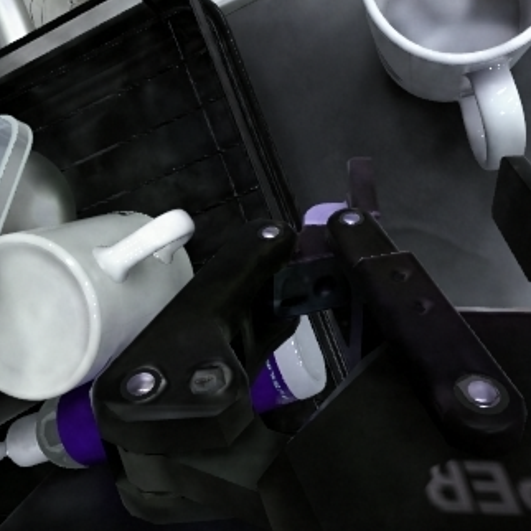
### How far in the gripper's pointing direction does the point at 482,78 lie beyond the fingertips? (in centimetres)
Looks like 7.4cm.

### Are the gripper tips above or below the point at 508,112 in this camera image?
The gripper tips appear below the point at 508,112 in the camera image.

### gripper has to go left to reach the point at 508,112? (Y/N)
N.

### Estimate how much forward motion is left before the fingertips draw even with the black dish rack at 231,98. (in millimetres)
54mm along the approach axis.

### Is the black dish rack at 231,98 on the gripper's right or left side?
Left, no doubt.

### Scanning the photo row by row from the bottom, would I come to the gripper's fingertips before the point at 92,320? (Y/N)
N.

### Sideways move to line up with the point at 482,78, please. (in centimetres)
I'd say 3.3cm to the right.

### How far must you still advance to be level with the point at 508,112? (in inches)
I'd say 2.5in.

